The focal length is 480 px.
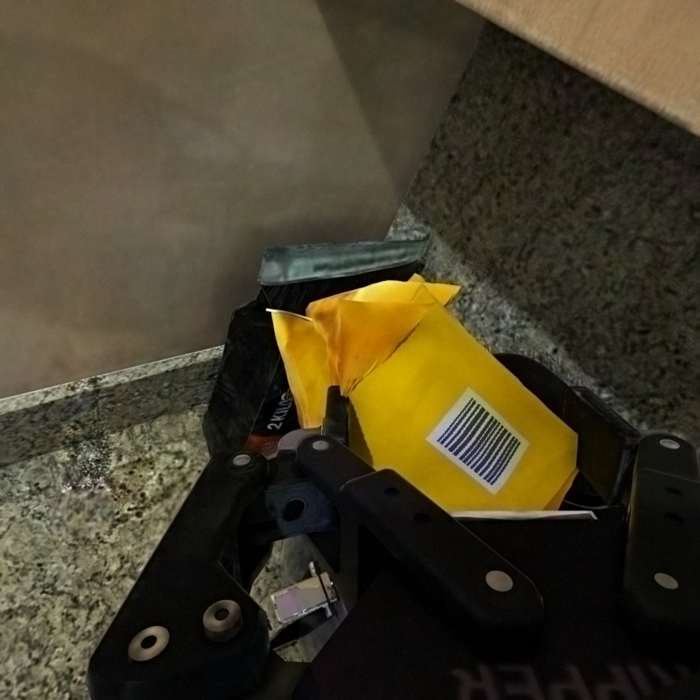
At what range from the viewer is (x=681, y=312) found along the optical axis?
0.47m

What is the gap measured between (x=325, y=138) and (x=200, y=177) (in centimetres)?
14.9

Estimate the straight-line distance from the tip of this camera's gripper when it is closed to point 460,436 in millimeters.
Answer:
35

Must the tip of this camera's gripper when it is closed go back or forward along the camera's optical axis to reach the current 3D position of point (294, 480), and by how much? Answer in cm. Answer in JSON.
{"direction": "back", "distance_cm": 5.8}

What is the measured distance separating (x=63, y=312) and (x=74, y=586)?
0.964 ft

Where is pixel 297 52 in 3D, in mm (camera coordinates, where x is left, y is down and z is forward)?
(48, -275, 443)

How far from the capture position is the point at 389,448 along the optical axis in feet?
0.47

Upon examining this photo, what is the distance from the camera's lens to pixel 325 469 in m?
0.11

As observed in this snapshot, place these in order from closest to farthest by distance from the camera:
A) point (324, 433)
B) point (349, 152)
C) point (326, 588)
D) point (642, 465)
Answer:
point (642, 465) → point (324, 433) → point (326, 588) → point (349, 152)

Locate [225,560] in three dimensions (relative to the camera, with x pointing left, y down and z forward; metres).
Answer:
(0.023, 0.038, 0.087)

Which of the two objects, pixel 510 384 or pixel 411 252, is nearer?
pixel 510 384

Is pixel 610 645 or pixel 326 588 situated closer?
pixel 610 645

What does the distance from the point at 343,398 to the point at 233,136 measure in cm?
40.2

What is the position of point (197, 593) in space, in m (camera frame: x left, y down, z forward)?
(0.024, 0.038, 0.075)

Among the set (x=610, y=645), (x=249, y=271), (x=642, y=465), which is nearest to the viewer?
(x=610, y=645)

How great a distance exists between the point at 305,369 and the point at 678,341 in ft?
1.47

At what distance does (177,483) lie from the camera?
0.63m

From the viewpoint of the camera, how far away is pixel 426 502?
0.09 metres

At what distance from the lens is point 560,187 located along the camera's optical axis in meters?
0.53

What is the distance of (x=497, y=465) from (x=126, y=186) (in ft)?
1.40

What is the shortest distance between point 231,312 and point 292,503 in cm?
56.2

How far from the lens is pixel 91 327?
0.53 meters

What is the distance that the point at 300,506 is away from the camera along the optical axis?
0.12 metres

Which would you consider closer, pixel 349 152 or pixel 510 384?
pixel 510 384

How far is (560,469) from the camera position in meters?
0.15

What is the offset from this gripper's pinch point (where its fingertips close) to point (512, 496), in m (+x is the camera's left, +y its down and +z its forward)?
(-0.013, 0.027, -0.025)

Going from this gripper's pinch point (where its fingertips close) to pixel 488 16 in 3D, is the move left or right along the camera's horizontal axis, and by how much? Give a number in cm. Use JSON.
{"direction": "right", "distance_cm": 3.7}
